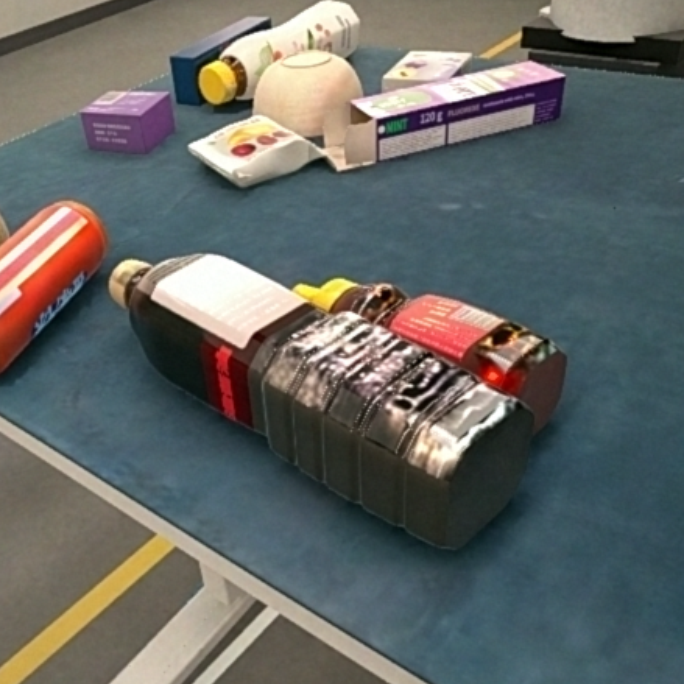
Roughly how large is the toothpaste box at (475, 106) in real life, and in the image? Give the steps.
Actual size ≈ 21.6 cm
Endpoints: (324, 140), (563, 87)
Apparent size = sqrt((563 - 324)^2 + (140 - 87)^2) = 245 px
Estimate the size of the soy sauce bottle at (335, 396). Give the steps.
Actual size ≈ 23.2 cm
Endpoints: (128, 285), (514, 492)
Apparent size = sqrt((514 - 128)^2 + (492 - 285)^2) = 438 px
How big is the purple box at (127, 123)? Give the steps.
Actual size ≈ 9.2 cm
Endpoints: (82, 123), (174, 123)
Apparent size = 174 - 82 = 92 px
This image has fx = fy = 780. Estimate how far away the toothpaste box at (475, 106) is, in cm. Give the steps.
Distance from the camera = focal length * actual size / apparent size = 780 * 21.6 / 245 = 68.8 cm
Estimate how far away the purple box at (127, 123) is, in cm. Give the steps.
Distance from the camera = focal length * actual size / apparent size = 780 * 9.2 / 92 = 78.0 cm
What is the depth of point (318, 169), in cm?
68.5
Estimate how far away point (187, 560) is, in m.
1.266
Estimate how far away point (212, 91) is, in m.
0.811
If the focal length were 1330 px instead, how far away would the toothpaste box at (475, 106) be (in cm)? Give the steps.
Distance from the camera = focal length * actual size / apparent size = 1330 * 21.6 / 245 = 117.3 cm
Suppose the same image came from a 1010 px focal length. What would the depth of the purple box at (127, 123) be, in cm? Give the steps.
Distance from the camera = focal length * actual size / apparent size = 1010 * 9.2 / 92 = 101.0 cm
